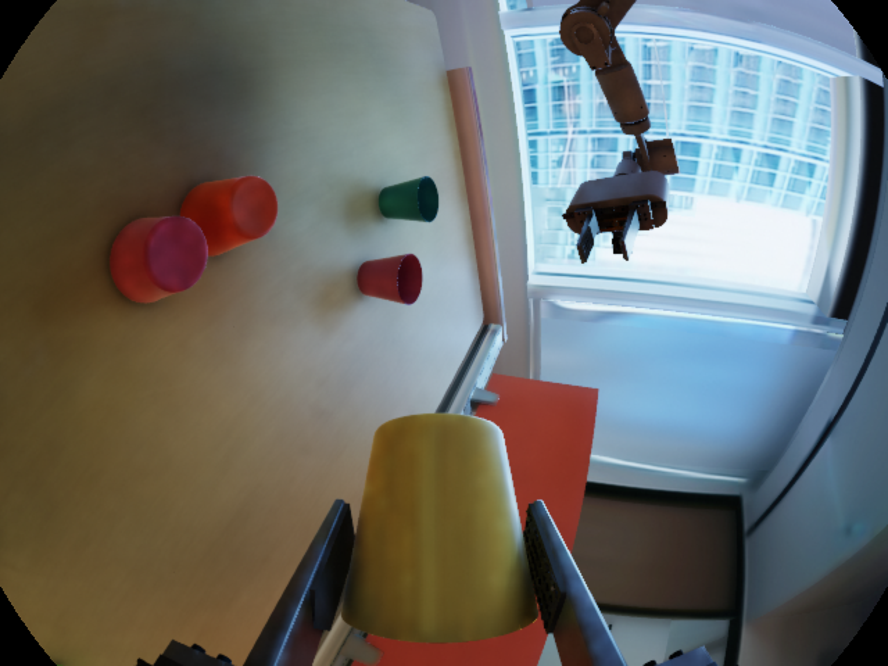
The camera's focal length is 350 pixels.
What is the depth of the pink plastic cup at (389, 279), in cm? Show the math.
True span ≈ 10.3 cm
Edge pixels: (356, 279), (423, 279)
Span in pixels = 423 − 356 = 67 px
Distance from the camera = focal length × true span / span in pixels = 350 × 10.3 / 67 = 53.8 cm
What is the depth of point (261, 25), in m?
0.26
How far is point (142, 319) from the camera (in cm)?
23.1
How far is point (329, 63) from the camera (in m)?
0.38
